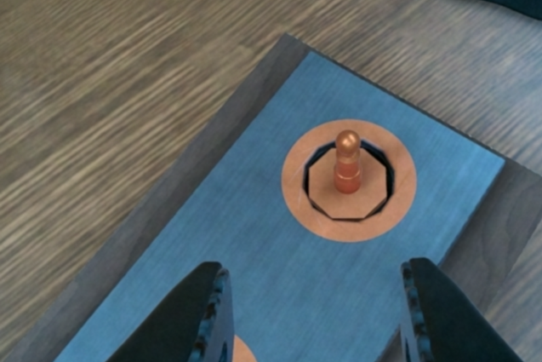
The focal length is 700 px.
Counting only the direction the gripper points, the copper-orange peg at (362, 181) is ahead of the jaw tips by 0.08 metres.
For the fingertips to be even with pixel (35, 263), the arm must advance 0.10 metres.
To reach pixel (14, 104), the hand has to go left.
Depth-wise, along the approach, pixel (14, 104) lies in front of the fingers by 0.16 metres.
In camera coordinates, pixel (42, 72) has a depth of 0.27 metres.
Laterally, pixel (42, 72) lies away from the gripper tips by 0.11 metres to the left.
